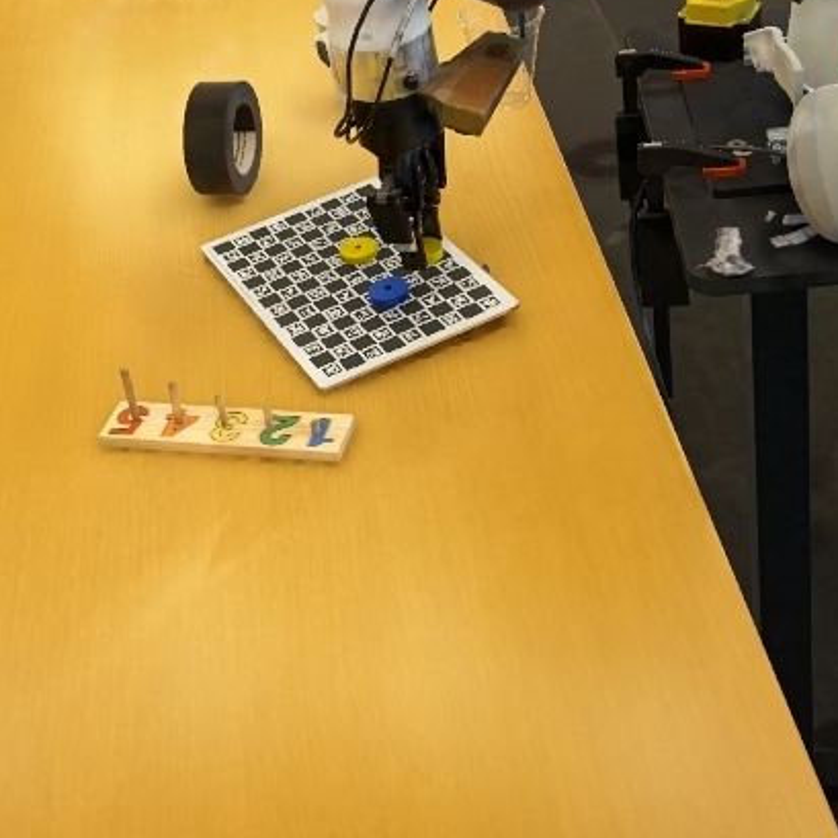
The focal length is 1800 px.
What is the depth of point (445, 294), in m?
1.659
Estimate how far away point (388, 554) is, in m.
1.379
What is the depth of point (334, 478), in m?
1.471
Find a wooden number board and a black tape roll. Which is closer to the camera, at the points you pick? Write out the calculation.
Wooden number board: at (228, 439), depth ≈ 151.9 cm
Black tape roll: at (218, 115), depth ≈ 185.4 cm
Compare the depths: 151.9 < 185.4
Closer to the camera: wooden number board
